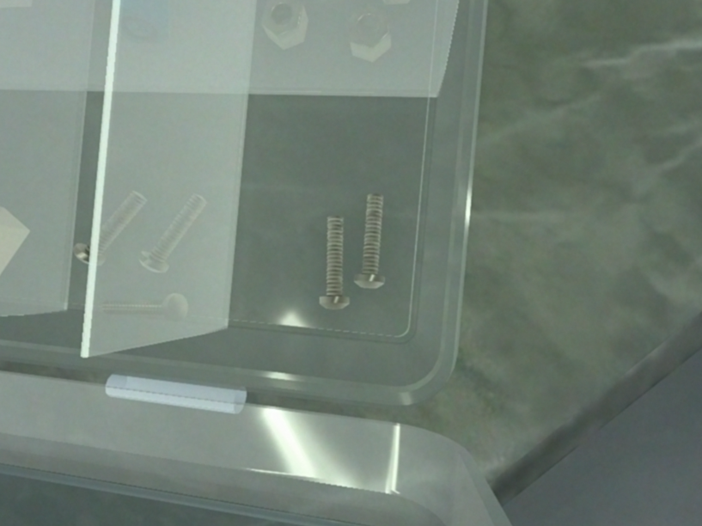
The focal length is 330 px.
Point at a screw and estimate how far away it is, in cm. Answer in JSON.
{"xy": [370, 255], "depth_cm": 7.8}
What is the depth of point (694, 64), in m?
0.078
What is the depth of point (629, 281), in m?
0.079
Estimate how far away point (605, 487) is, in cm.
9.9
